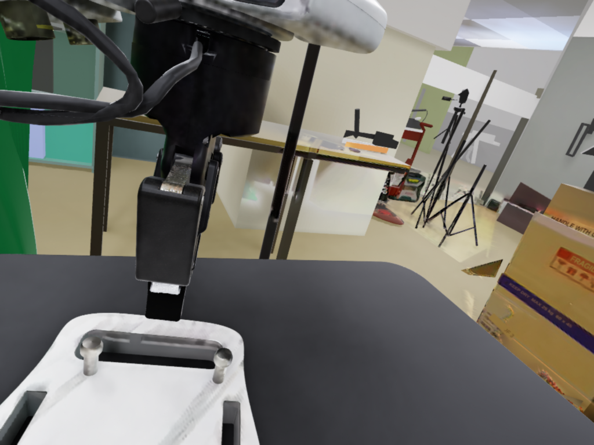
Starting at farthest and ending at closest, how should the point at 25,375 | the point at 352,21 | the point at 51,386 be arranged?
the point at 25,375, the point at 51,386, the point at 352,21

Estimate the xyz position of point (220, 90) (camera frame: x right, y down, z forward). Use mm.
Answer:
(-38, -65, 170)

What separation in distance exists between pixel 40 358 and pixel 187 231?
17.4 centimetres

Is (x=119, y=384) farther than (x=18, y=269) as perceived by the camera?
No

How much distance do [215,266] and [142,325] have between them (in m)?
0.143

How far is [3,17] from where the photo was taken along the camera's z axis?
0.142 meters

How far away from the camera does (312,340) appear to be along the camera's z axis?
0.331m

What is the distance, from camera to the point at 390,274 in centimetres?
50.1

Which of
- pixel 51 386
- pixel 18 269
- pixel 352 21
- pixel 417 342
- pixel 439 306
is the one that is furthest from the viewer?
pixel 439 306

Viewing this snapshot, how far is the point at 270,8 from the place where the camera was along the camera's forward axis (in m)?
0.128

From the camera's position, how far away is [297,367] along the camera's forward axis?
0.969 ft

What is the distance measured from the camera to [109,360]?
25.5 cm

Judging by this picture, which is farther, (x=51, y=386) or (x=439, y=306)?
(x=439, y=306)

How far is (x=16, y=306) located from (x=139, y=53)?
0.235 metres

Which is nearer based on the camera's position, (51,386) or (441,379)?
(51,386)

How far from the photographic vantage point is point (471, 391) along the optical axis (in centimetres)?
32.4

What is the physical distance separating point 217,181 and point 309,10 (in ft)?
0.449

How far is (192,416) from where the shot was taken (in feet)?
0.688

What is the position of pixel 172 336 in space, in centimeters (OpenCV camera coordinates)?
(-9.4, 8.7, 26.3)

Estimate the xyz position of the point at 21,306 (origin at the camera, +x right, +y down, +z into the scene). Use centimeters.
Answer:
(-22.1, 6.7, 27.9)

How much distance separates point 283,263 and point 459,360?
0.225 meters

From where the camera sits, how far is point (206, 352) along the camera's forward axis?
0.898ft

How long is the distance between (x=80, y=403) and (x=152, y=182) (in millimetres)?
143
